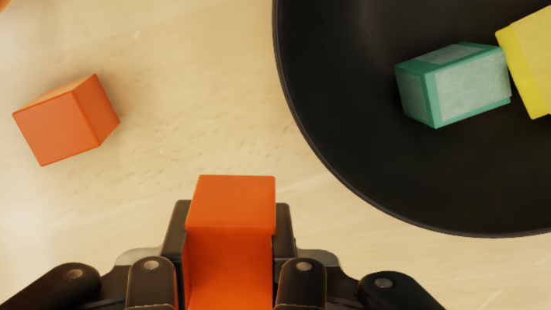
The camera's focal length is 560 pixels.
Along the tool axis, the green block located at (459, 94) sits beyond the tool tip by 0.050 meters.
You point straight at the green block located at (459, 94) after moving 0.090 meters to the right and 0.032 meters up.
